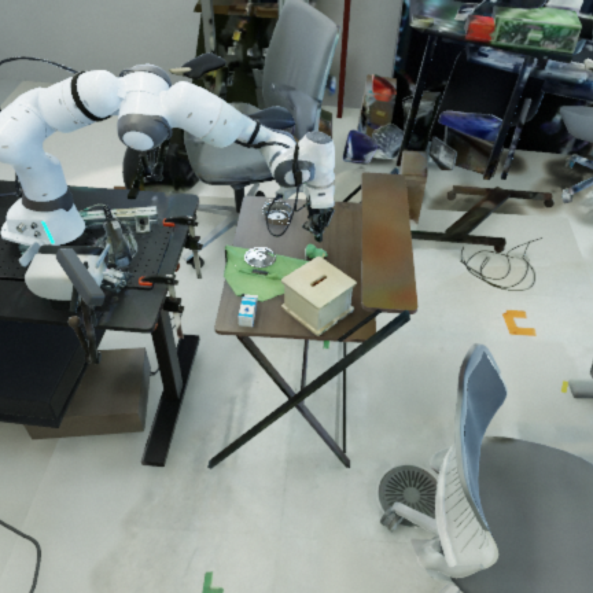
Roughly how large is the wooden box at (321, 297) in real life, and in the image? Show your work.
Real size: about 19.8 cm
Edges: (291, 273), (345, 316)
Size in pixels = sqrt((345 - 291)^2 + (316 - 273)^2) = 69 px
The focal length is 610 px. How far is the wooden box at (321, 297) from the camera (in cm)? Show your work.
Depth = focal length * real size / size in pixels = 610 * 19.8 / 69 = 175.0 cm
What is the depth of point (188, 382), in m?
2.413
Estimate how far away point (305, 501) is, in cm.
207.6
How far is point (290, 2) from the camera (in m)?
2.477
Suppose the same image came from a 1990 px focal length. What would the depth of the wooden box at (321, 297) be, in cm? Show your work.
Depth = focal length * real size / size in pixels = 1990 * 19.8 / 69 = 571.0 cm
